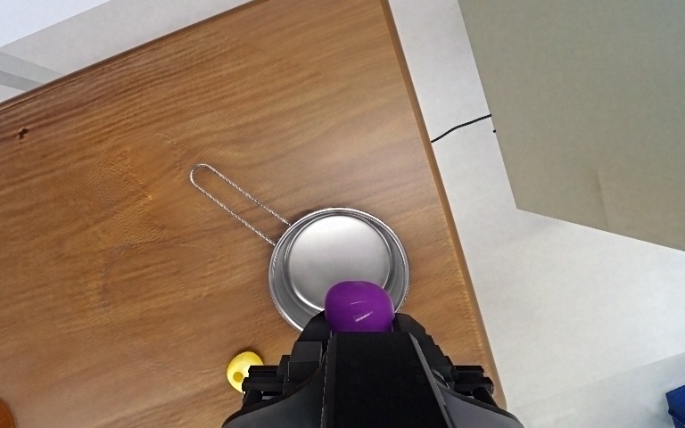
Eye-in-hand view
- estimated depth of the silver pot located at (329, 235): 0.209 metres
- front-most of the spot at (123, 381), the spot at (363, 66): The spot at (363, 66)
- the spot at (39, 293) observed depth: 0.215 metres
- estimated depth of the spot at (375, 122): 0.198 metres
- camera-to-spot at (158, 313) distance: 0.218 metres
- depth reading for the spot at (149, 234): 0.209 metres
- d(the silver pot located at (329, 235), the spot at (123, 381)): 0.214 metres
